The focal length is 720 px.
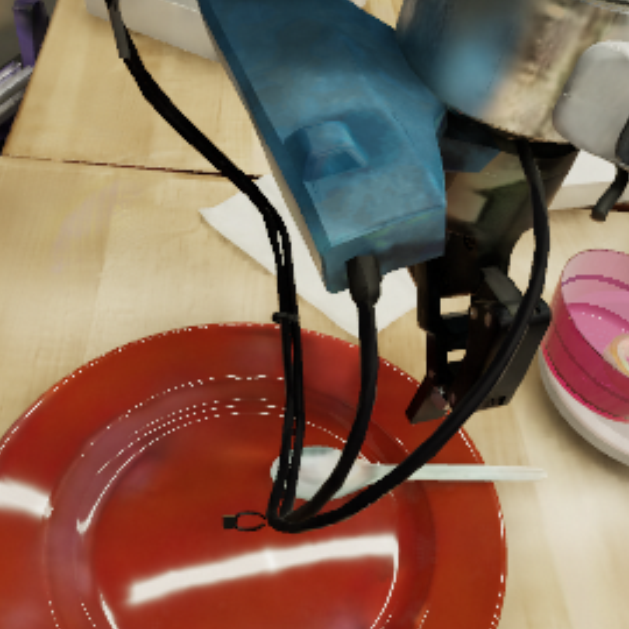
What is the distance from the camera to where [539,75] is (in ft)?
0.730

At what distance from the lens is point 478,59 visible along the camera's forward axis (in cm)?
22.7

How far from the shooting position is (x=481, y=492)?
376mm

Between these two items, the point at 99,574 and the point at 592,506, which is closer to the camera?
the point at 99,574

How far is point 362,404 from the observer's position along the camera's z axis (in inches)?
7.43

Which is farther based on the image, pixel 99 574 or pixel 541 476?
pixel 541 476

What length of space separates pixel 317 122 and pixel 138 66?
115mm

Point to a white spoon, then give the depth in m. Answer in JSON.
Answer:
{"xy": [488, 471], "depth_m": 0.380}

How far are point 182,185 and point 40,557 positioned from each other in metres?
0.313

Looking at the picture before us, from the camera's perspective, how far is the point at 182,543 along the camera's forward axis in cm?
36.3

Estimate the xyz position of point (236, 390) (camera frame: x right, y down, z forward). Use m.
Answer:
(-0.044, 0.046, 0.428)

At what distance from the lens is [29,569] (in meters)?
0.335

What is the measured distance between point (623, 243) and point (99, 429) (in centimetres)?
43.7

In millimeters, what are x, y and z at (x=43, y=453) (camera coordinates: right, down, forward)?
(-134, 71, 375)

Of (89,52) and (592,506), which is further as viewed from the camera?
(89,52)

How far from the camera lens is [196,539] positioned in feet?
1.199

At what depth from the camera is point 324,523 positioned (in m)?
0.212

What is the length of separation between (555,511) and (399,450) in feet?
0.324

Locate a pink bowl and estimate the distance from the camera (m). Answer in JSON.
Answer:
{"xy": [625, 301], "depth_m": 0.483}
